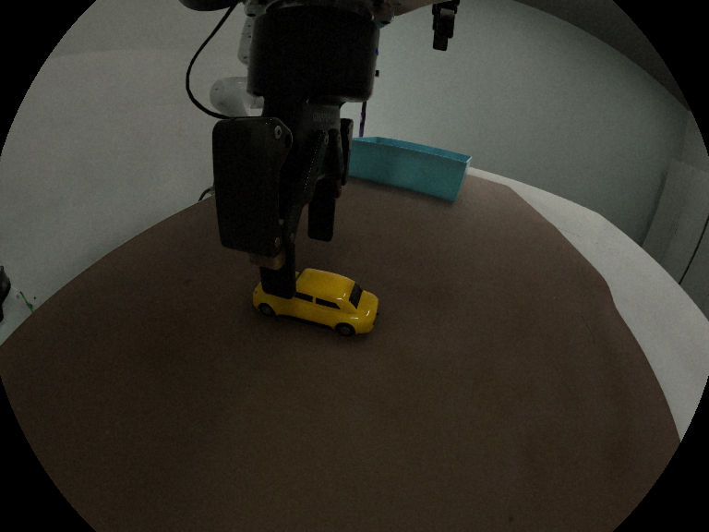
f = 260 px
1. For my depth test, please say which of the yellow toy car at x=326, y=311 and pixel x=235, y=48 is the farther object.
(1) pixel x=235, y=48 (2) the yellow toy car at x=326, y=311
(1) pixel x=235, y=48
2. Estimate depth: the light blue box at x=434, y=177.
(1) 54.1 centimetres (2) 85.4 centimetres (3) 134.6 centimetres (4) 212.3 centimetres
(1) 54.1 centimetres
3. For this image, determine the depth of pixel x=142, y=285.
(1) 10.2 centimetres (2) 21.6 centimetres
(2) 21.6 centimetres
